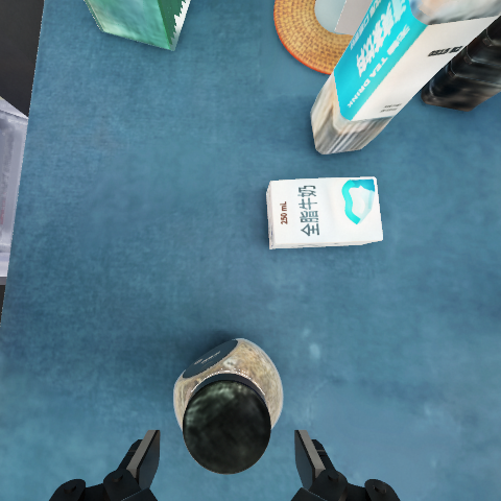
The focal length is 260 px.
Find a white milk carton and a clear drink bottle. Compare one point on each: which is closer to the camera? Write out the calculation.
White milk carton: at (317, 216), depth ≈ 25.1 cm
Clear drink bottle: at (348, 106), depth ≈ 21.8 cm
Depths: 21.8 < 25.1
Answer: clear drink bottle
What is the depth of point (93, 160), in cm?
30.2
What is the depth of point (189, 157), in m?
0.302
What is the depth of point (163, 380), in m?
0.278
